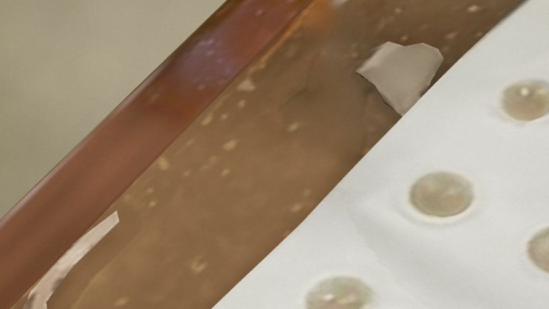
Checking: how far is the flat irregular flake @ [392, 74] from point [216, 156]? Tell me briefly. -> Around 6 cm, point to point.
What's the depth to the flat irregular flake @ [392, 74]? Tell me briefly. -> 46 cm or so.
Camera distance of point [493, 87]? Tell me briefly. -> 43 cm, roughly.
